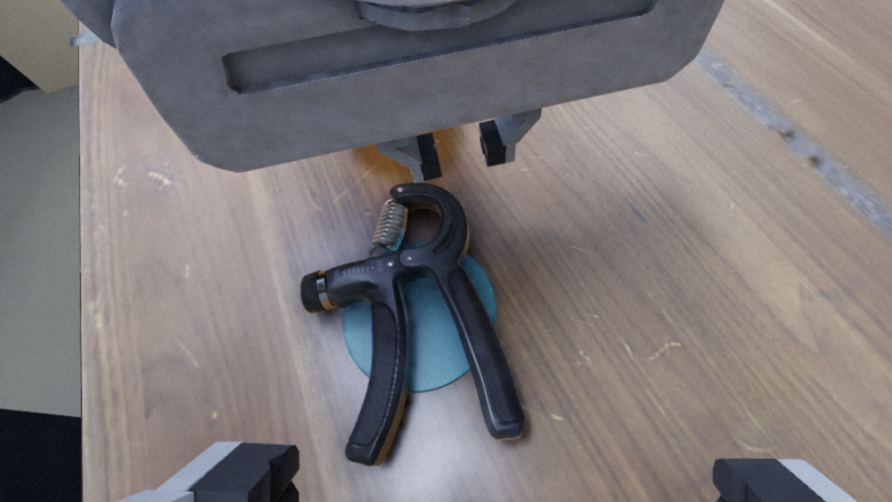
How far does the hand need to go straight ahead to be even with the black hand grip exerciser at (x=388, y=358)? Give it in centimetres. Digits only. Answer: 13
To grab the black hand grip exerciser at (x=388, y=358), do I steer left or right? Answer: left
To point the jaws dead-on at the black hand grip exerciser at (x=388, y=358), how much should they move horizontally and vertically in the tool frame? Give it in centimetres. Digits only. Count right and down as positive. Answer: -6, 2
